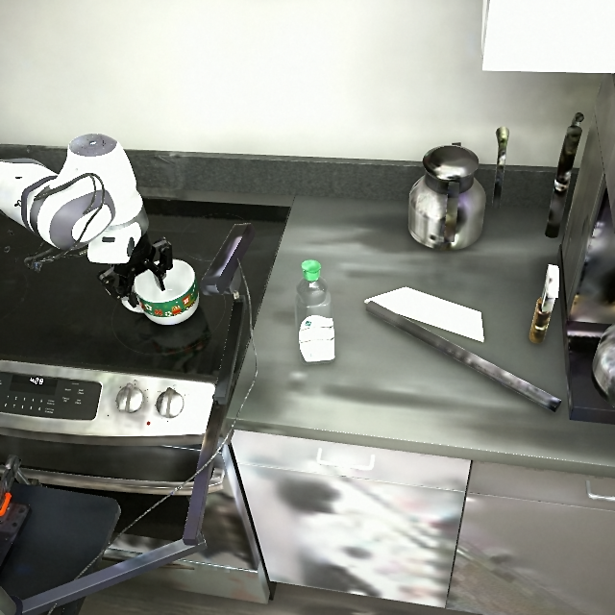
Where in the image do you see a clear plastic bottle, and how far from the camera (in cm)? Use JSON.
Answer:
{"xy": [308, 332], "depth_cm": 127.2}

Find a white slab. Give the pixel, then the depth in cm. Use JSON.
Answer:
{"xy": [416, 300], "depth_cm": 140.9}

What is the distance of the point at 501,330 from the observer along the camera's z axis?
136.5cm

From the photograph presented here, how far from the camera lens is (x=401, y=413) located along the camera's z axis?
1251 mm

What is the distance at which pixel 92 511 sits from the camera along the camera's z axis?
3.937ft

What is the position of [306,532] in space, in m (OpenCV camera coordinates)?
(-0.003, 0.512, 1.610)

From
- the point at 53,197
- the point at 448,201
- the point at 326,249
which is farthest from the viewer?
the point at 326,249

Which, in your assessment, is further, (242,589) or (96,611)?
(96,611)

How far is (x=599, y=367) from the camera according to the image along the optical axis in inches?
46.42

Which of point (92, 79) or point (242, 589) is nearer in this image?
point (92, 79)

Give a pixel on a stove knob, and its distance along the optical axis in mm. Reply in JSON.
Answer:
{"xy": [130, 395], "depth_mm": 1308}

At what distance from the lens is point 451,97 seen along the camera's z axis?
146.8 centimetres

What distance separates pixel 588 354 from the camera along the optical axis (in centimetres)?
126.1

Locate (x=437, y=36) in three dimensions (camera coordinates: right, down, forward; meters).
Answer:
(0.253, -0.528, 1.379)

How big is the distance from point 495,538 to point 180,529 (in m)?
0.70

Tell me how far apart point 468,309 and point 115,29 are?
0.94 metres

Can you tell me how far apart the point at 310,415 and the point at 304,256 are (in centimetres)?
42.0

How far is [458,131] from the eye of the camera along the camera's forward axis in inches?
59.94

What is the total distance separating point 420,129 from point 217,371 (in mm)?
684

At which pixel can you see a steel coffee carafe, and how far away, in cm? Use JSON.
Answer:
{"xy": [431, 223], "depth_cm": 148.5}

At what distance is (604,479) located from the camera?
123.5 cm

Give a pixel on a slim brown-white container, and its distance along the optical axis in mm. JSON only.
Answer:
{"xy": [545, 300], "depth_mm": 1223}
